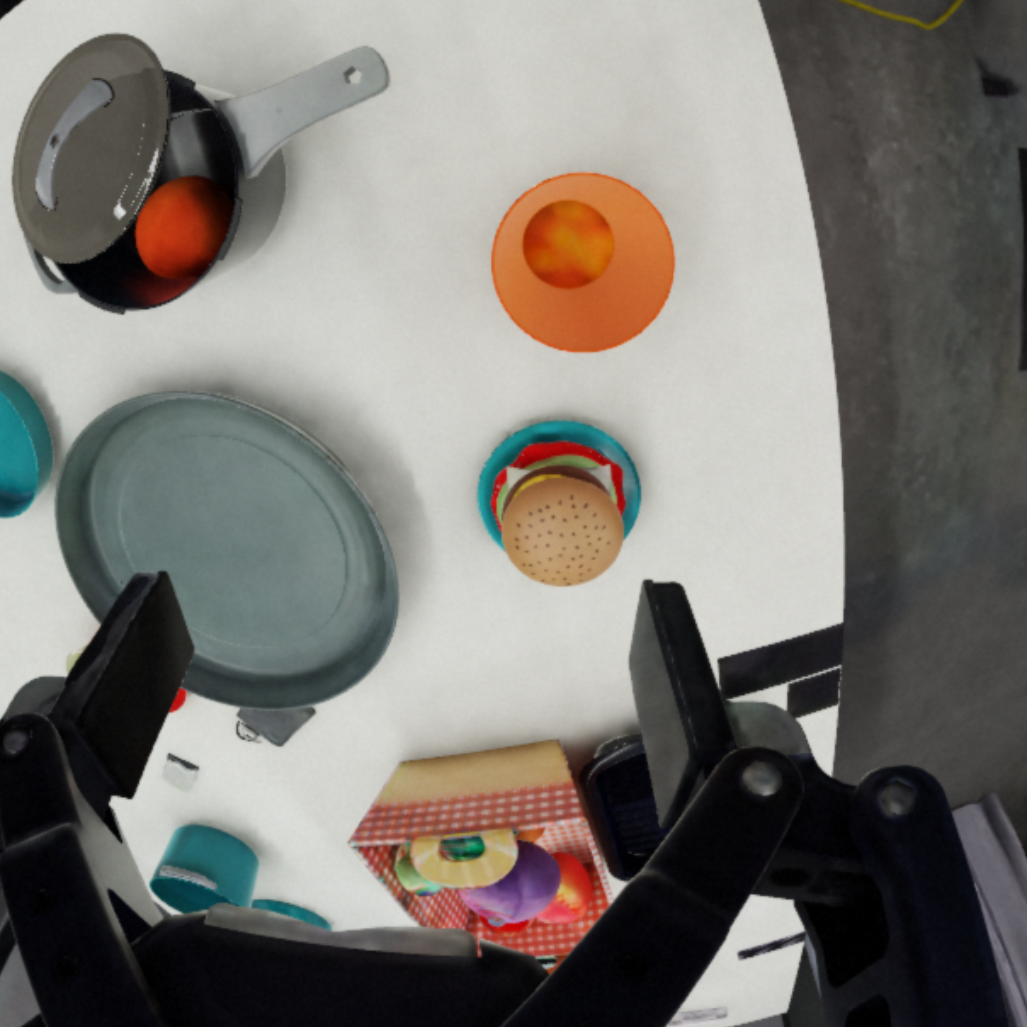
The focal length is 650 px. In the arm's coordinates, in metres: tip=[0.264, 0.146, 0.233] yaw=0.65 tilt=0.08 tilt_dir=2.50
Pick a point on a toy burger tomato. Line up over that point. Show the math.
Toy burger tomato: at (553, 449)
Going straight down, the gripper lands at: (471, 309)
Offset right in the image ≈ 0.047 m
Offset up in the image ≈ -0.074 m
Image right, in the arm's axes = (cos(yaw), sin(yaw)) = (cos(0.65), sin(0.65)) = (0.796, 0.605)
Image up, in the arm's axes = (-sin(yaw), cos(yaw)) = (-0.605, 0.796)
Move = offset right × image right + offset up × image up = 0.047 × (0.796, 0.605) + (-0.074) × (-0.605, 0.796) = (0.082, -0.030) m
New position = tip + move = (0.264, 0.146) + (0.082, -0.030) = (0.346, 0.116) m
Length of the move = √(0.082² + (-0.030)²) = 0.087 m
Lined up to begin with (within 0.02 m)? 0.087 ≥ 0.02, so no
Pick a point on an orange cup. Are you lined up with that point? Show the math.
Orange cup: at (573, 289)
Going straight down, the gripper lands at: (471, 309)
Offset right in the image ≈ 0.055 m
Offset up in the image ≈ 0.012 m
Image right, in the arm's axes = (cos(yaw), sin(yaw)) = (cos(0.65), sin(0.65)) = (0.796, 0.605)
Image up, in the arm's axes = (-sin(yaw), cos(yaw)) = (-0.605, 0.796)
Move = offset right × image right + offset up × image up = 0.055 × (0.796, 0.605) + 0.012 × (-0.605, 0.796) = (0.037, 0.043) m
New position = tip + move = (0.264, 0.146) + (0.037, 0.043) = (0.301, 0.189) m
Length of the move = √(0.037² + 0.043²) = 0.057 m
Lined up (within 0.02 m)? 0.057 ≥ 0.02, so no
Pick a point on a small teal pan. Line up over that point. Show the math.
Small teal pan: at (11, 471)
Going straight down, the gripper lands at: (471, 309)
Offset right in the image ≈ -0.355 m
Offset up in the image ≈ -0.104 m
Image right, in the arm's axes = (cos(yaw), sin(yaw)) = (cos(0.65), sin(0.65)) = (0.796, 0.605)
Image up, in the arm's axes = (-sin(yaw), cos(yaw)) = (-0.605, 0.796)
Move = offset right × image right + offset up × image up = -0.355 × (0.796, 0.605) + (-0.104) × (-0.605, 0.796) = (-0.220, -0.298) m
New position = tip + move = (0.264, 0.146) + (-0.220, -0.298) = (0.044, -0.152) m
Length of the move = √((-0.220)² + (-0.298)²) = 0.370 m
Lined up to begin with (within 0.02 m)? 0.370 ≥ 0.02, so no
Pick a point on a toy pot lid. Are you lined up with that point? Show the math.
Toy pot lid: at (101, 101)
Going straight down, the gripper lands at: (471, 309)
Offset right in the image ≈ -0.157 m
Offset up in the image ≈ 0.123 m
Image right, in the arm's axes = (cos(yaw), sin(yaw)) = (cos(0.65), sin(0.65)) = (0.796, 0.605)
Image up, in the arm's axes = (-sin(yaw), cos(yaw)) = (-0.605, 0.796)
Move = offset right × image right + offset up × image up = -0.157 × (0.796, 0.605) + 0.123 × (-0.605, 0.796) = (-0.199, 0.003) m
New position = tip + move = (0.264, 0.146) + (-0.199, 0.003) = (0.065, 0.149) m
Length of the move = √((-0.199)² + 0.003²) = 0.199 m
Lined up (within 0.02 m)? 0.199 ≥ 0.02, so no
